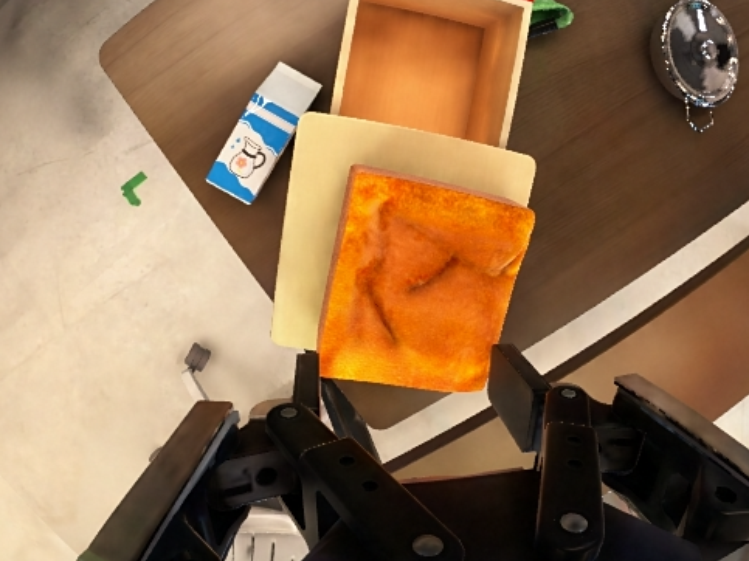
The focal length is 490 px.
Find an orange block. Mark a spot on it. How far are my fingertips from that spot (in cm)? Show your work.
Where the fingertips would meet: at (404, 368), depth ≈ 17.1 cm
Orange block: at (441, 312), depth ≈ 24.6 cm
Forward = object depth − fingertip depth = 24.6 − 17.1 = 7.5 cm
Right of the fingertips ≈ 2.8 cm
Down from the fingertips ≈ -2.2 cm
Distance = √(forward² + right² + down²) = √(7.5² + 2.8² + (-2.2)²) = 8.3 cm
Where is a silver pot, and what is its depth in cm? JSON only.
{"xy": [658, 45], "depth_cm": 31.9}
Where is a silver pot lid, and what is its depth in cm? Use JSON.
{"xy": [715, 55], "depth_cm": 29.7}
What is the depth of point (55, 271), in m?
1.127
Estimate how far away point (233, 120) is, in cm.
36.2
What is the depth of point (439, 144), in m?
0.272
